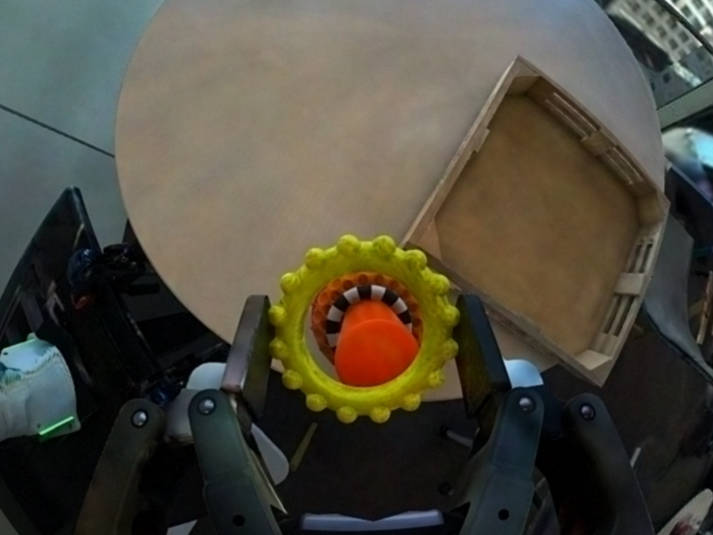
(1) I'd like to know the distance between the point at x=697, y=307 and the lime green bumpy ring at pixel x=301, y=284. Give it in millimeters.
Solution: 1928 millimeters
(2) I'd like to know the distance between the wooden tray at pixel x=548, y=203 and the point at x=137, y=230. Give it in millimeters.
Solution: 512 millimeters
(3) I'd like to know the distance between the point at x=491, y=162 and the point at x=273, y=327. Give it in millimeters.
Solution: 320 millimeters
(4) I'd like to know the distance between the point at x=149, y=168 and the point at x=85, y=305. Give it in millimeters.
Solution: 257 millimeters
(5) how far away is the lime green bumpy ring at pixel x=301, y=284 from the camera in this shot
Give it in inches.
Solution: 4.0 inches
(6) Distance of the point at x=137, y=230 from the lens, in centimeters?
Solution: 32.9 centimeters
